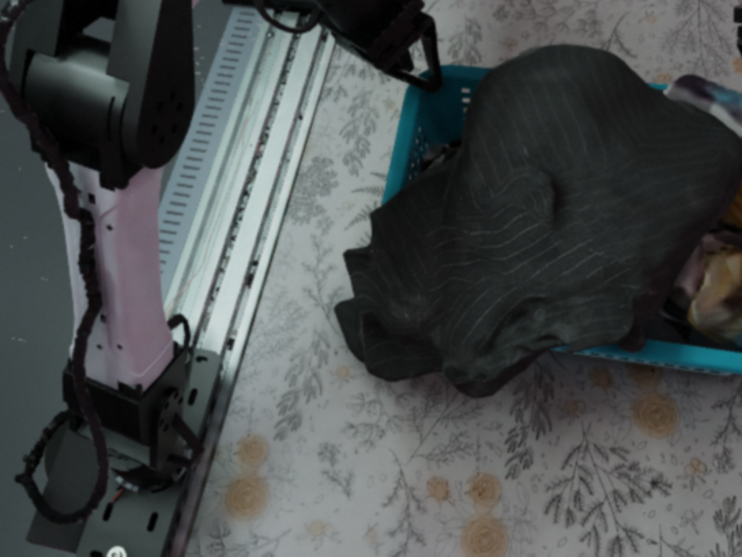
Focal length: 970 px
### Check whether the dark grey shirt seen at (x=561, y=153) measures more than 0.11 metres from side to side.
Yes

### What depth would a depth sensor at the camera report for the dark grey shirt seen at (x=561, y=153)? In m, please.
~0.755 metres

